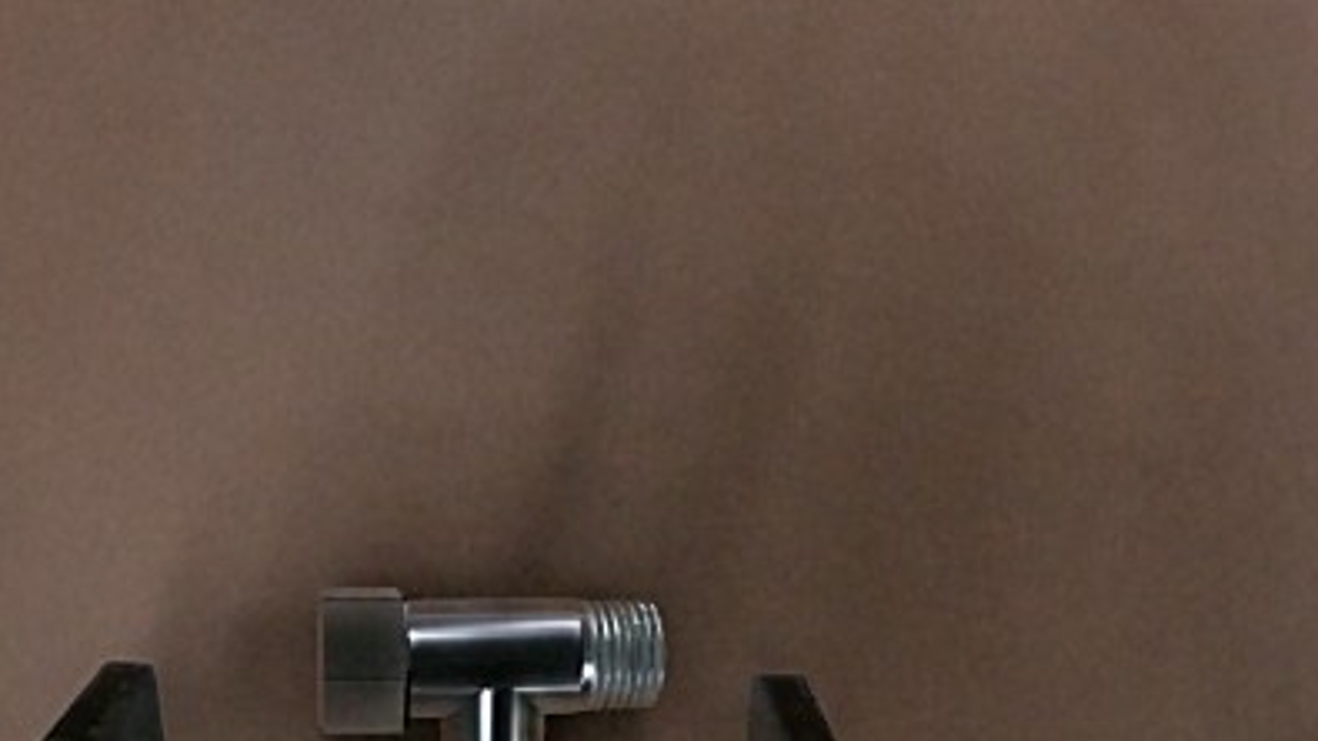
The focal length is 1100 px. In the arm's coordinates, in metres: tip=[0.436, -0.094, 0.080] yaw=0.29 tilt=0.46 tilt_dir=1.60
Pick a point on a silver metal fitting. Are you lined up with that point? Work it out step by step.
Silver metal fitting: at (488, 685)
Going straight down, the gripper lands at: (458, 697)
Gap right in the image ≈ 0.006 m
Gap up in the image ≈ 0.001 m
Image right, in the arm's axes = (cos(yaw), sin(yaw)) = (cos(0.29), sin(0.29)) = (0.958, 0.286)
Image up, in the arm's axes = (-sin(yaw), cos(yaw)) = (-0.286, 0.958)
Move = gap right · image right + gap up · image up = 0.006 · (0.958, 0.286) + 0.001 · (-0.286, 0.958) = (0.005, 0.003) m
Target = tip + move = (0.436, -0.094) + (0.005, 0.003) = (0.441, -0.091) m
Distance to move = √(0.005² + 0.003²) = 0.006 m
Lined up (within 0.02 m)? 0.006 < 0.02, so yes
